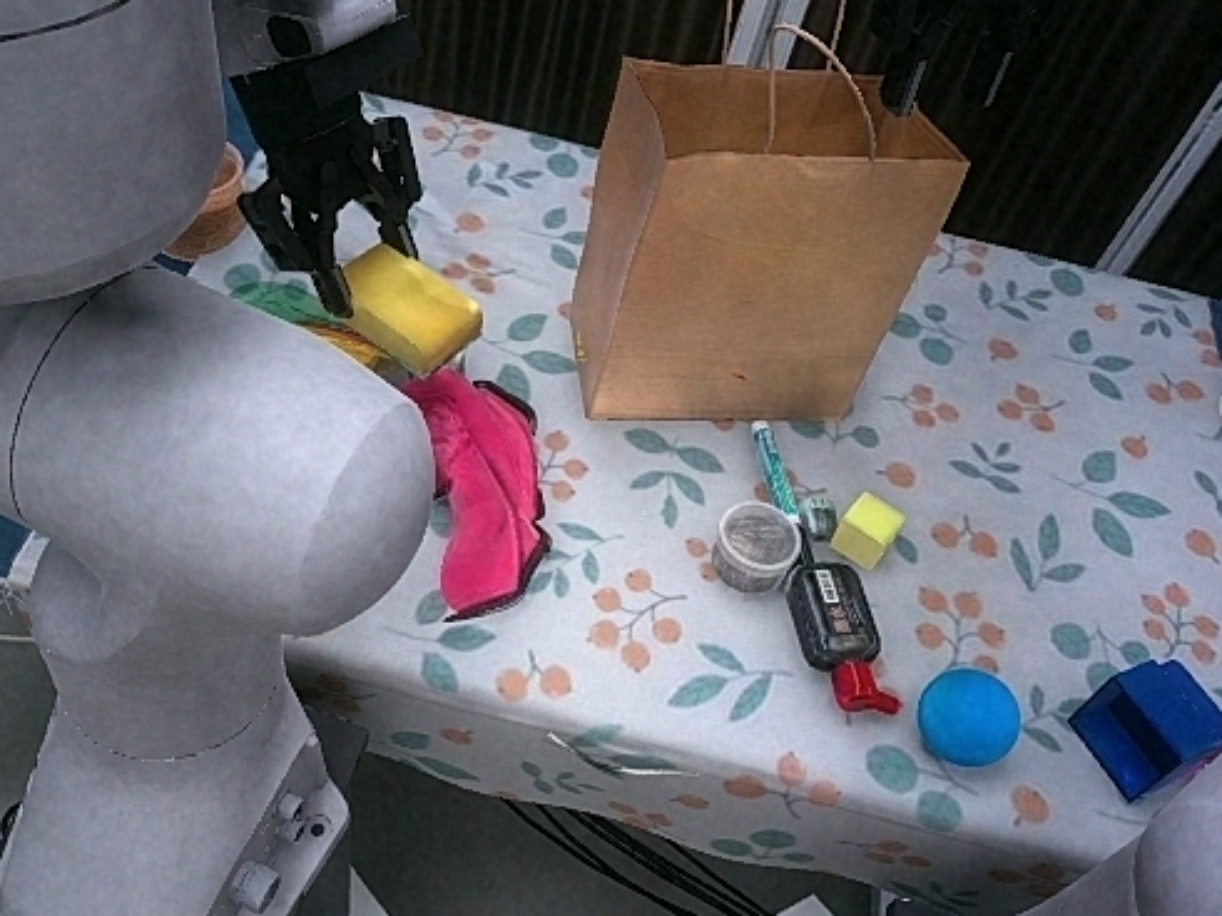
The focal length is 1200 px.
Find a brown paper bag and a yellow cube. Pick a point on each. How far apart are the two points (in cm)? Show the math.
Brown paper bag: at (820, 212), depth ≈ 78.7 cm
Yellow cube: at (857, 536), depth ≈ 85.8 cm
Offset in the image plane ≈ 22.1 cm
Depth offset = 85.8 - 78.7 = 7.1 cm
Straight-line distance = sqrt(offset in the image plane^2 + depth offset^2) = sqrt(22.1^2 + 7.1^2) = 23.2 cm
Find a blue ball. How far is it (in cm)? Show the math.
Pixel: (961, 713)
Opposite edges: (968, 667), (968, 766)
Size in pixels = 766 - 667 = 99 px
Real size ≈ 6.1 cm
Depth = focal length * real size / size in pixels = 1200 * 6.1 / 99 = 73.9 cm
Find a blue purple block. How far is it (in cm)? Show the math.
Pixel: (1156, 752)
Opposite edges: (1100, 765), (1201, 688)
Size in pixels = sqrt((1201 - 1100)^2 + (765 - 688)^2) = 127 px
Real size ≈ 8.1 cm
Depth = focal length * real size / size in pixels = 1200 * 8.1 / 127 = 76.5 cm
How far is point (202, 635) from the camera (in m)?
0.452
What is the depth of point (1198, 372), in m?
1.045
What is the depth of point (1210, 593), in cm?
89.6
